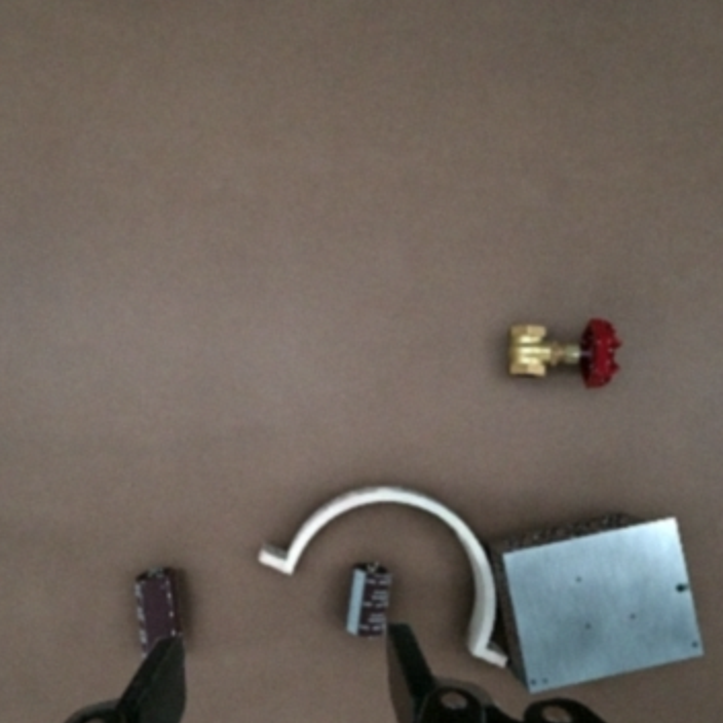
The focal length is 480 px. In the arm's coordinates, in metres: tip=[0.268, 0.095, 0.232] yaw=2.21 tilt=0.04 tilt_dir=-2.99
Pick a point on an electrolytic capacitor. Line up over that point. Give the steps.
Electrolytic capacitor: pixel (165, 600)
Where the gripper would land: (296, 509)
Gap right in the picture ≈ -0.099 m
Gap up in the picture ≈ -0.054 m
Picture right, in the arm's axes = (cos(yaw), sin(yaw)) = (cos(2.21), sin(2.21)) = (-0.597, 0.803)
Picture up, in the arm's axes = (-sin(yaw), cos(yaw)) = (-0.803, -0.597)
Move = gap right * picture right + gap up * picture up = -0.099 * (-0.597, 0.803) + (-0.054) * (-0.803, -0.597) = (0.102, -0.047) m
New position = tip + move = (0.268, 0.095) + (0.102, -0.047) = (0.370, 0.048) m
Length of the move = sqrt(0.102^2 + (-0.047)^2) = 0.112 m
Already lined up (within 0.02 m)? 0.112 >= 0.02, so no
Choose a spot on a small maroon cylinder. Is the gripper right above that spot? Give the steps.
Small maroon cylinder: pixel (366, 580)
Where the gripper would land: (296, 509)
Gap right in the picture ≈ 0.048 m
Gap up in the picture ≈ -0.049 m
Picture right, in the arm's axes = (cos(yaw), sin(yaw)) = (cos(2.21), sin(2.21)) = (-0.597, 0.803)
Picture up, in the arm's axes = (-sin(yaw), cos(yaw)) = (-0.803, -0.597)
Move = gap right * picture right + gap up * picture up = 0.048 * (-0.597, 0.803) + (-0.049) * (-0.803, -0.597) = (0.011, 0.068) m
New position = tip + move = (0.268, 0.095) + (0.011, 0.068) = (0.279, 0.163) m
Length of the move = sqrt(0.011^2 + 0.068^2) = 0.069 m
Lined up (within 0.02 m)? 0.069 >= 0.02, so no
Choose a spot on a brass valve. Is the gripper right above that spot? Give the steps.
Brass valve: pixel (526, 358)
Where the gripper would land: (296, 509)
Gap right in the picture ≈ 0.182 m
Gap up in the picture ≈ 0.106 m
Picture right, in the arm's axes = (cos(yaw), sin(yaw)) = (cos(2.21), sin(2.21)) = (-0.597, 0.803)
Picture up, in the arm's axes = (-sin(yaw), cos(yaw)) = (-0.803, -0.597)
Move = gap right * picture right + gap up * picture up = 0.182 * (-0.597, 0.803) + 0.106 * (-0.803, -0.597) = (-0.194, 0.083) m
New position = tip + move = (0.268, 0.095) + (-0.194, 0.083) = (0.074, 0.178) m
Length of the move = sqrt((-0.194)^2 + 0.083^2) = 0.211 m
Lined up (within 0.02 m)? 0.211 >= 0.02, so no
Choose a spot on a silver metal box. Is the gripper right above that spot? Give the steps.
Silver metal box: pixel (569, 592)
Where the gripper would land: (296, 509)
Gap right in the picture ≈ 0.191 m
Gap up in the picture ≈ -0.065 m
Picture right, in the arm's axes = (cos(yaw), sin(yaw)) = (cos(2.21), sin(2.21)) = (-0.597, 0.803)
Picture up, in the arm's axes = (-sin(yaw), cos(yaw)) = (-0.803, -0.597)
Move = gap right * picture right + gap up * picture up = 0.191 * (-0.597, 0.803) + (-0.065) * (-0.803, -0.597) = (-0.062, 0.192) m
New position = tip + move = (0.268, 0.095) + (-0.062, 0.192) = (0.206, 0.287) m
Length of the move = sqrt((-0.062)^2 + 0.192^2) = 0.202 m
Lined up (within 0.02 m)? 0.202 >= 0.02, so no
